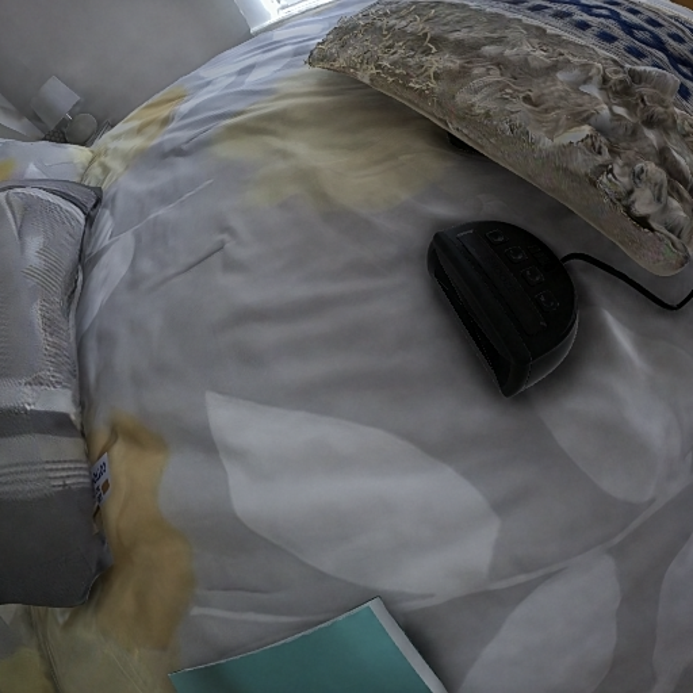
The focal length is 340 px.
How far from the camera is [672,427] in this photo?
0.371 ft

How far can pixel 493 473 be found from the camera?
0.152 metres

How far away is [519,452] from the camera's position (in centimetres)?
15.3

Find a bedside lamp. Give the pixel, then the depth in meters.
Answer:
(49, 106), 0.667 meters

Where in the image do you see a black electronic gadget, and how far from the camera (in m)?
[487, 263], 0.158 m

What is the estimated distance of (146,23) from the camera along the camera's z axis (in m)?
0.676

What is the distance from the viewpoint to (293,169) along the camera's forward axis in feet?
0.962

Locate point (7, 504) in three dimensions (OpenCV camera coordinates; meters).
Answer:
(-0.262, 0.122, 0.148)

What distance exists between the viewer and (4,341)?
211 mm

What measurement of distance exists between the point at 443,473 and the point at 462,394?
1.72 inches

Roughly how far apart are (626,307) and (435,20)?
248mm

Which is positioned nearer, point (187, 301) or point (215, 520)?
point (215, 520)

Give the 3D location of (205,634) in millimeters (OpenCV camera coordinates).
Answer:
(-92, 187, 152)

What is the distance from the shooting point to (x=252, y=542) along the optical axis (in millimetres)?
170

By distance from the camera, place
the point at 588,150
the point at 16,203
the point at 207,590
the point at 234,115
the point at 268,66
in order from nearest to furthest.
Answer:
1. the point at 588,150
2. the point at 207,590
3. the point at 16,203
4. the point at 234,115
5. the point at 268,66

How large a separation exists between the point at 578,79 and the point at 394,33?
0.172 m

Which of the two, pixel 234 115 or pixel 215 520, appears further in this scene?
pixel 234 115

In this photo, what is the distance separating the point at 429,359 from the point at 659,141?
18.2 centimetres

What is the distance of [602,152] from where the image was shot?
0.107 meters
